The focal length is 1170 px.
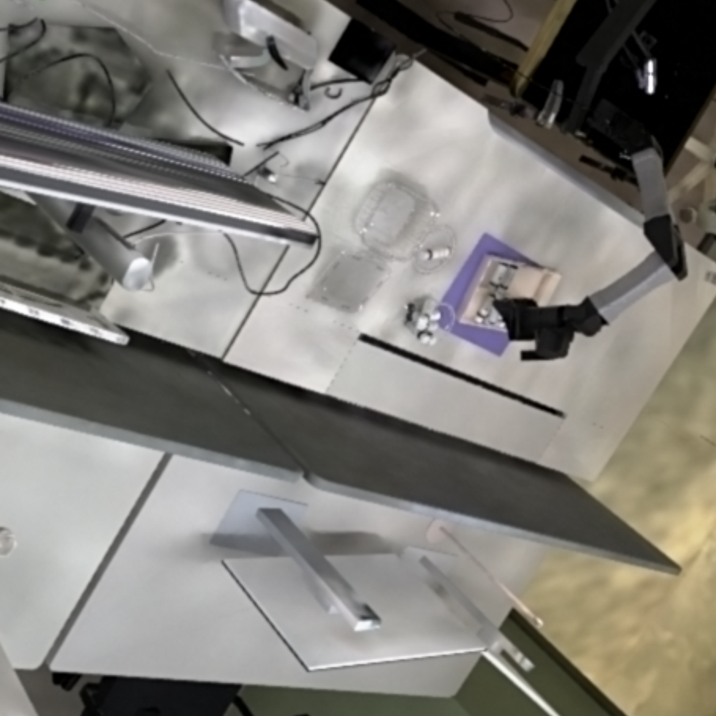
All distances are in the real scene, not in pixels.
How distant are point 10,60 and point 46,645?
1.374 meters

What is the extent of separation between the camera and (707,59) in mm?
2964

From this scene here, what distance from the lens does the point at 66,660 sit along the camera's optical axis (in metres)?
2.712

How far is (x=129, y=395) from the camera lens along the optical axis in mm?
2096

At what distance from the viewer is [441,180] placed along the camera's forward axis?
2.647m

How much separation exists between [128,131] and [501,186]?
1012 millimetres

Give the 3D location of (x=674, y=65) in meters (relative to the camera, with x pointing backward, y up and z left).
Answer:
(-2.853, 0.717, -0.773)

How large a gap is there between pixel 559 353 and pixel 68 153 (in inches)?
52.84

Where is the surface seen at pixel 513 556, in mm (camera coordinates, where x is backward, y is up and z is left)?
(-3632, -599, -473)

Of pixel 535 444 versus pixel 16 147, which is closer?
pixel 16 147

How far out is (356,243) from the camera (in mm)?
2590

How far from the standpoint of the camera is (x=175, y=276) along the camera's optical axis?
2341mm

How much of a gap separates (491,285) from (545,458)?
0.765 meters

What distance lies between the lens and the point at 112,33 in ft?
6.508

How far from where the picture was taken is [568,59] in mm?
2654

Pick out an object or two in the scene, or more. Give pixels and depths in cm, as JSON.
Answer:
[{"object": "clear plastic container", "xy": [413, 225], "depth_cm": 263.8}, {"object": "monitor", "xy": [145, 170], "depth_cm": 179.7}]

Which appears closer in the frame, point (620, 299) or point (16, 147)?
point (16, 147)
